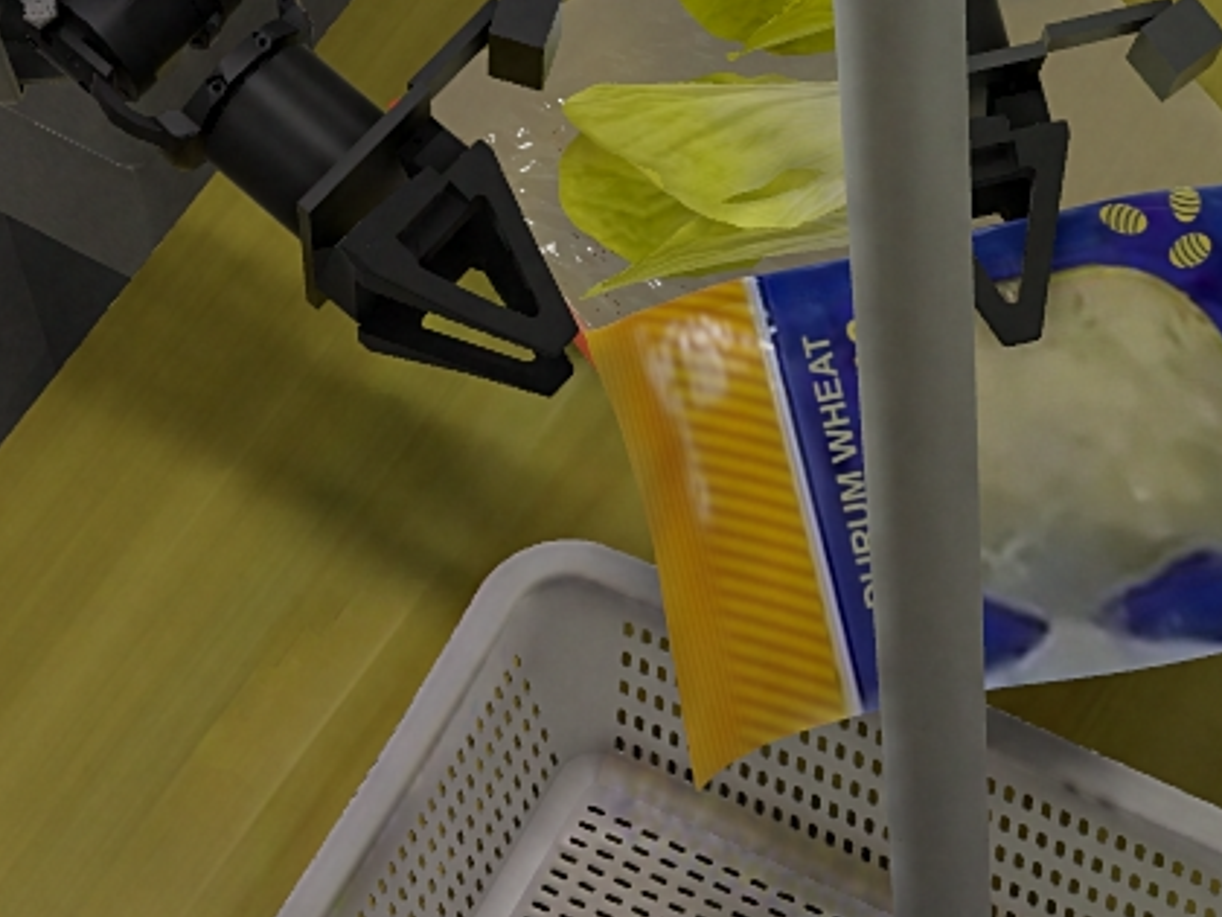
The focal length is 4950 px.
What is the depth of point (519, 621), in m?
1.874
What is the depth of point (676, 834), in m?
1.921
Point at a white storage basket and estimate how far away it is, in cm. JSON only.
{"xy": [562, 595], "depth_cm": 188.2}
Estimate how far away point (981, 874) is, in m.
1.082
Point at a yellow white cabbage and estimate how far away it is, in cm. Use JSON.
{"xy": [711, 211], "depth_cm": 197.6}
